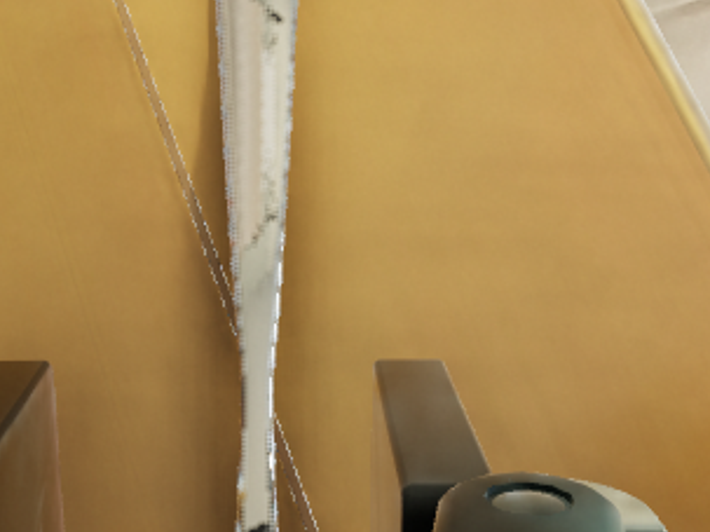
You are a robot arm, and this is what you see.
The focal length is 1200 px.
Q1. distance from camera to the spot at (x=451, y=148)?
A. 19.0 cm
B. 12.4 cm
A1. A

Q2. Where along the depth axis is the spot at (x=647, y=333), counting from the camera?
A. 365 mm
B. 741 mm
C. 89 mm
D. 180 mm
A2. D

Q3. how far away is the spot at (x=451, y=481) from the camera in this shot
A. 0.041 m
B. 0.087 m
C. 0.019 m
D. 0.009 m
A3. B

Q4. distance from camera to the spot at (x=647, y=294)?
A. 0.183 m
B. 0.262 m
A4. A

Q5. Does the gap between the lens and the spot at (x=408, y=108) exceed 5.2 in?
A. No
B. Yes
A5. B

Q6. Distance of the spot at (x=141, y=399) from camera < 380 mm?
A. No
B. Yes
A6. B

